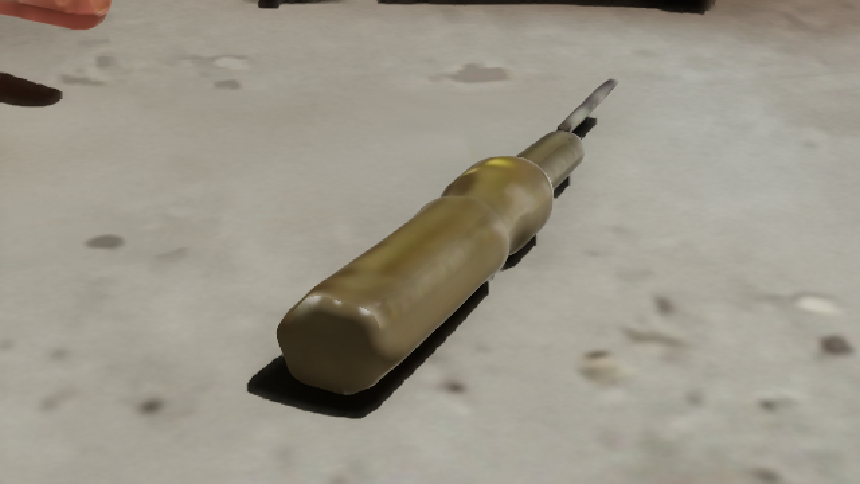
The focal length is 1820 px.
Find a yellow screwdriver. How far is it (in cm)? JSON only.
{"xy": [376, 293], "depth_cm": 29.0}
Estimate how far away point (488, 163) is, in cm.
34.1
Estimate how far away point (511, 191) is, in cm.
33.3
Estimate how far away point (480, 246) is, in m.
0.317
